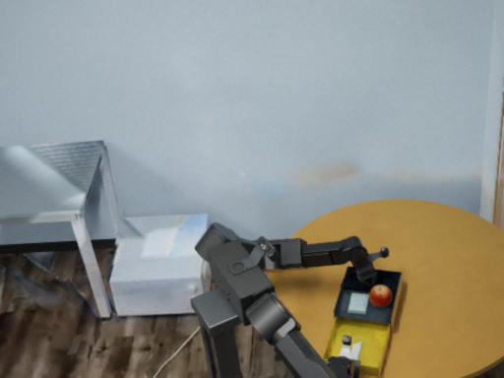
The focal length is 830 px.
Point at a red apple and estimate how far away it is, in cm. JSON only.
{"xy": [377, 297], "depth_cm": 293.3}
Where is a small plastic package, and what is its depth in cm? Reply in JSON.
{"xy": [362, 300], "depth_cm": 299.7}
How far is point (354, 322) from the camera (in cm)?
300.0
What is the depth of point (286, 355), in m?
2.366
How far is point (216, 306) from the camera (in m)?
2.605
